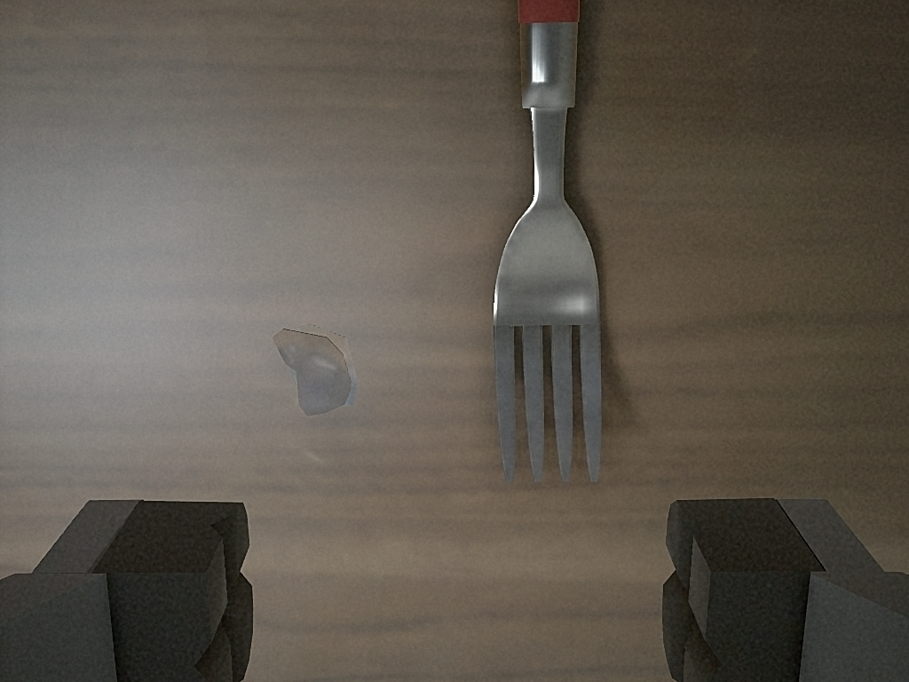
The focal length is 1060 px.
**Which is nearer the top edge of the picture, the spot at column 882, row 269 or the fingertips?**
The spot at column 882, row 269

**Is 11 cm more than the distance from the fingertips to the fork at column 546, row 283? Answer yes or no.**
No

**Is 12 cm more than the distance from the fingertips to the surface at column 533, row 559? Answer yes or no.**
No

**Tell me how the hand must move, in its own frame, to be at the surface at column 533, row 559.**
Right by 2.0 cm; down by 7.8 cm; forward by 14.6 cm

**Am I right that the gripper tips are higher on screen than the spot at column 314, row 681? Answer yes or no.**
Yes

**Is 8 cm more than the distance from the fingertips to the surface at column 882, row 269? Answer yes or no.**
No

